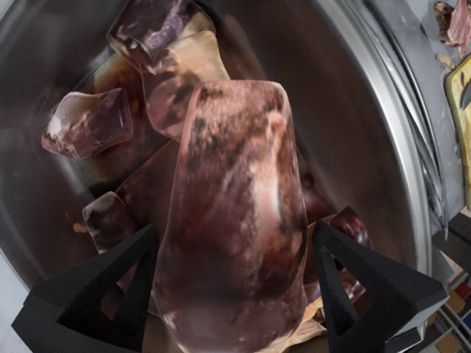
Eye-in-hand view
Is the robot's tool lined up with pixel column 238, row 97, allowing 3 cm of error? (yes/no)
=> No
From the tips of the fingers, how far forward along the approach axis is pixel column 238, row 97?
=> 2.5 cm
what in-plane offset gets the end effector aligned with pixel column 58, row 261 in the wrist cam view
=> 18.8 cm left, 7.4 cm down
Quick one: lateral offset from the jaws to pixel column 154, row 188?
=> 8.0 cm left
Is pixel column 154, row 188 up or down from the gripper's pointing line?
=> Down
